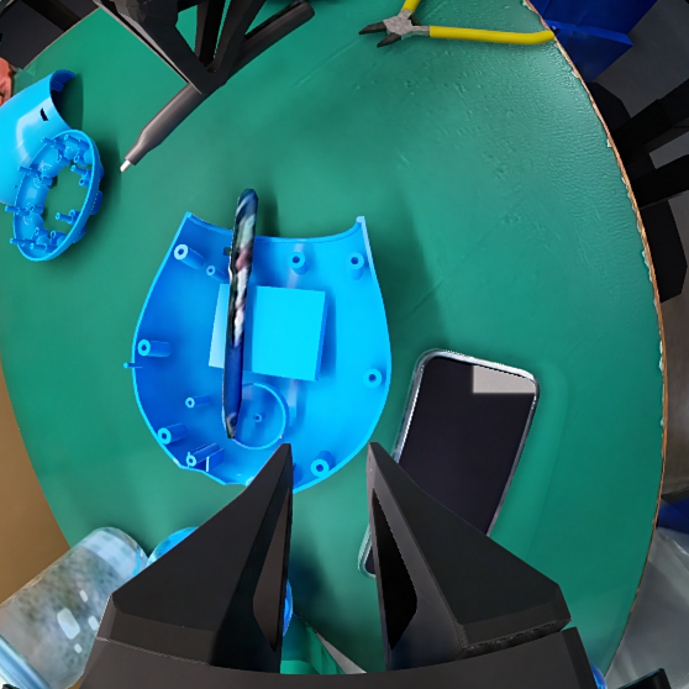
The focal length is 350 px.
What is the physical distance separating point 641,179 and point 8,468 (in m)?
0.965

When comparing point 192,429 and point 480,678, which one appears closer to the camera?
point 480,678

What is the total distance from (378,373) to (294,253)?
83 mm

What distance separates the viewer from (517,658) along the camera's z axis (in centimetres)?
2.8

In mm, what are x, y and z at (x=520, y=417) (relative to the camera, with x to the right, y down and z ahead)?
(108, 44, 193)

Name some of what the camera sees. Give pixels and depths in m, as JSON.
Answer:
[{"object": "blue patterned pen", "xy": [240, 280], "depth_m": 0.182}, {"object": "blue plastic ring", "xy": [43, 172], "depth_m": 0.202}, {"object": "yellow-handled pliers", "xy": [404, 29], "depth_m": 0.176}, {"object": "blue plastic dome cap", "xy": [20, 135], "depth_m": 0.172}]

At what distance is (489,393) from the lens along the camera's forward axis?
0.194m

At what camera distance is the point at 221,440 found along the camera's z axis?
18.8 cm

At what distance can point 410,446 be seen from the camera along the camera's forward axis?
0.199 metres

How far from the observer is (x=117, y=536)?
0.223 m

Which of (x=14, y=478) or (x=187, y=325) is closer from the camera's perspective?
(x=187, y=325)

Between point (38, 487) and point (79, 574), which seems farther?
point (38, 487)

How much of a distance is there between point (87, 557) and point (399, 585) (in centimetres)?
25.8

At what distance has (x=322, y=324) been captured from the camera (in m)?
0.191

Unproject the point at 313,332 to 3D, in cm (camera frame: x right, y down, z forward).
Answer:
(-1.7, -0.6, 18.8)

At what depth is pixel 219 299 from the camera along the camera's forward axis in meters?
0.193

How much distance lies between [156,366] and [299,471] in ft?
0.327

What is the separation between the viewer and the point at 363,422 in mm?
169
